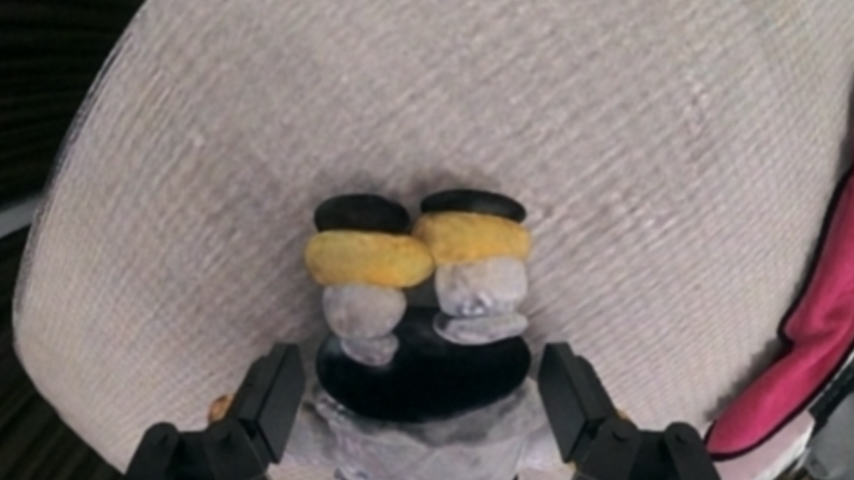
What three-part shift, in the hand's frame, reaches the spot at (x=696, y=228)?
right: 13.5 cm / up: 3.7 cm / forward: 3.2 cm

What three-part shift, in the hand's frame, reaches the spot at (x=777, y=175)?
right: 20.1 cm / up: 7.0 cm / forward: 3.2 cm

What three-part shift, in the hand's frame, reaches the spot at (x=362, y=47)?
left: 2.1 cm / up: 10.5 cm / forward: 3.2 cm

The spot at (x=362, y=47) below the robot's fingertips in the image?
no

